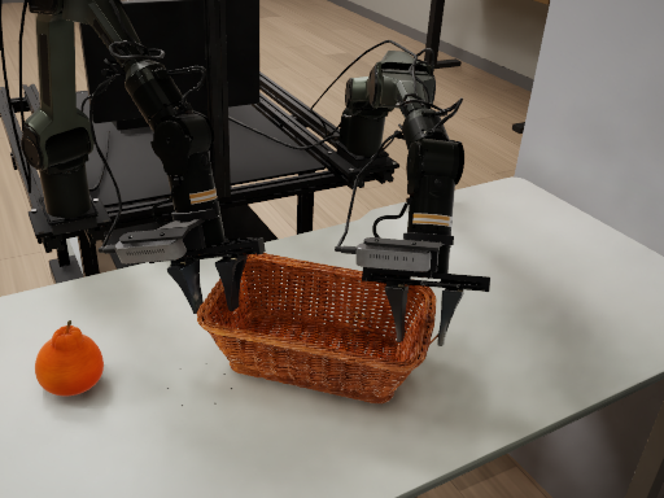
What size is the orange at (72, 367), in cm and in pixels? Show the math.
Real size ≈ 8.1 cm
Edges: (45, 343), (92, 386)
Apparent size = √((92 − 45)² + (386 − 343)²) = 64 px
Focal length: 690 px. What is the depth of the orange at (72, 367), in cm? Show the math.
Distance from the camera = focal length × real size ÷ apparent size = 690 × 8.1 ÷ 64 = 87.3 cm
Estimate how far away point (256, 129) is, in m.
1.673
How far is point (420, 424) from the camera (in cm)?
88.3
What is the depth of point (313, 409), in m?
0.897
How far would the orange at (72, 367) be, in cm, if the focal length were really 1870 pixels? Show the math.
Distance from the camera = focal length × real size ÷ apparent size = 1870 × 8.1 ÷ 64 = 236.7 cm
